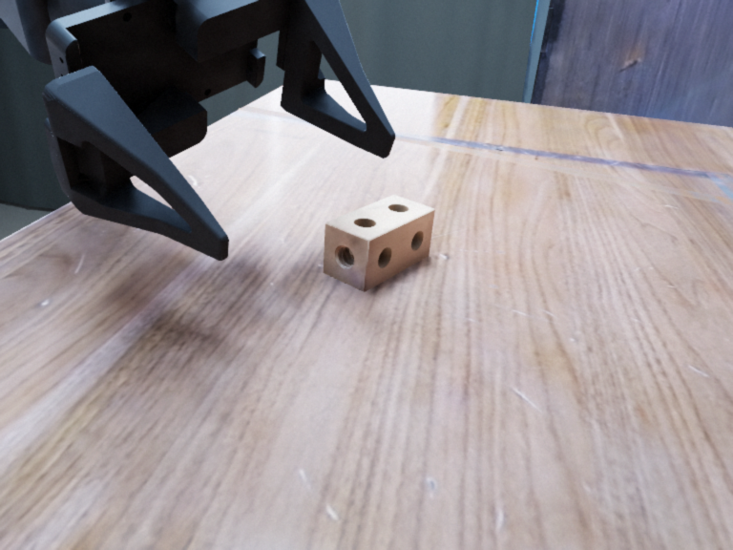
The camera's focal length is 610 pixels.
The surface at (133, 535) and the wooden block @ (356, 245) sit about 17 cm from each other.
The surface at (65, 180) and the surface at (574, 521) sit about 23 cm from each other.
The surface at (593, 479) and the surface at (665, 324) sit about 13 cm from each other.
The surface at (138, 266) and the surface at (430, 215) sit about 16 cm from each other.
